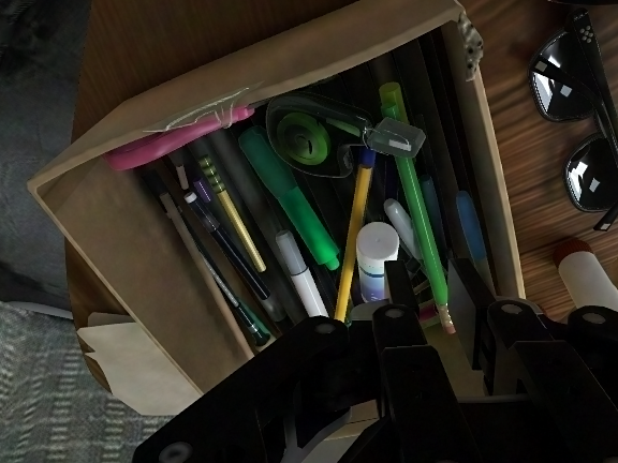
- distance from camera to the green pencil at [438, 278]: 10.9 inches
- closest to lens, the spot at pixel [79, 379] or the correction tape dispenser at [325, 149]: the correction tape dispenser at [325, 149]
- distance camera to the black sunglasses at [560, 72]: 10.0 inches
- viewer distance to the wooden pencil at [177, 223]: 11.3 inches
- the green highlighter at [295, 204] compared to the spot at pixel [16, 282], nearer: the green highlighter at [295, 204]
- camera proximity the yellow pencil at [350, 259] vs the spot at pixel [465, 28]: the spot at pixel [465, 28]
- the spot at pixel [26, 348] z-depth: 32.0 inches
